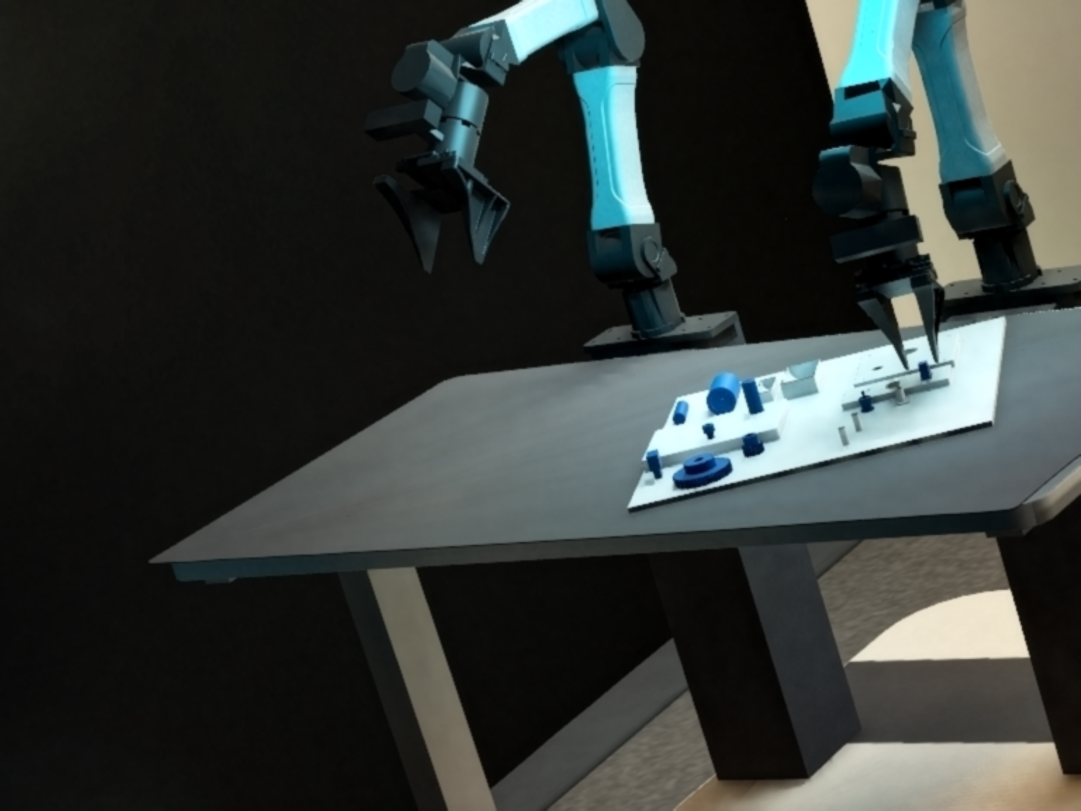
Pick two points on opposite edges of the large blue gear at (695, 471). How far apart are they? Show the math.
Real span ≈ 6.2 cm
Edges: (672, 480), (730, 460)
Span in pixels = √((730 - 672)² + (480 - 460)²) = 61 px
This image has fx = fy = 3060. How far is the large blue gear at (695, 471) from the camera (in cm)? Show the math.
Depth = focal length · real span / span in pixels = 3060 · 6.2 / 61 = 311.0 cm
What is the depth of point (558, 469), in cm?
339.0
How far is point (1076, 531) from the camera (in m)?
3.478
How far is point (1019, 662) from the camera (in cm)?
400.2
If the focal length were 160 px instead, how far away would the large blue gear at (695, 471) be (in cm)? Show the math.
Depth = focal length · real span / span in pixels = 160 · 6.2 / 61 = 16.3 cm
